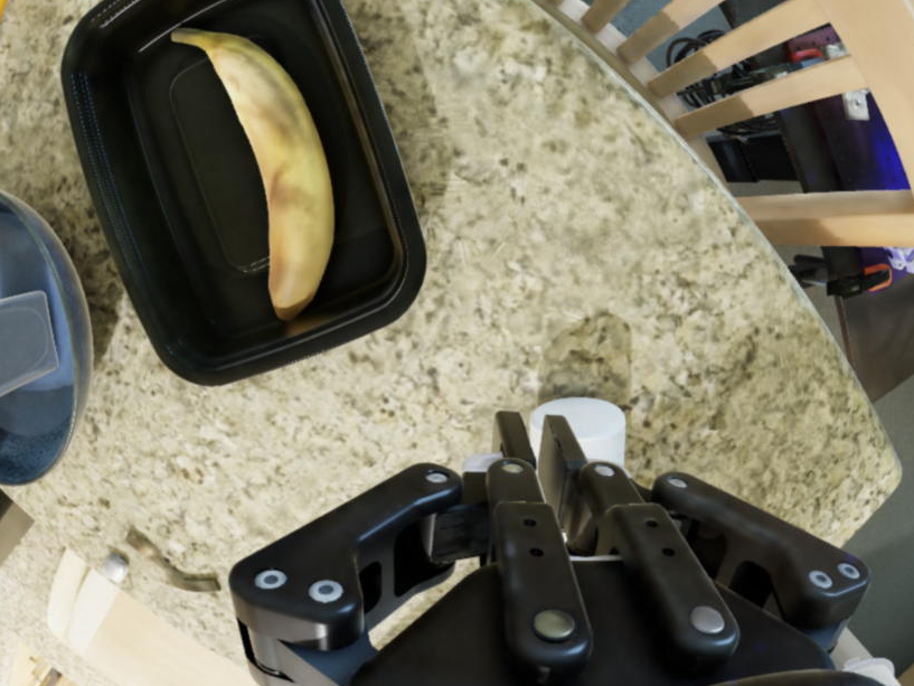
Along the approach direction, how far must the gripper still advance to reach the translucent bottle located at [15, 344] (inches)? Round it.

Around 3 inches.

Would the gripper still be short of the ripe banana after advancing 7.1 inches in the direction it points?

No.

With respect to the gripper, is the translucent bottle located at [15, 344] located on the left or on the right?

Left.

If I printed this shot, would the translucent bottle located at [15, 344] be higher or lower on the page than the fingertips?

Higher.

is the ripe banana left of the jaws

Yes.

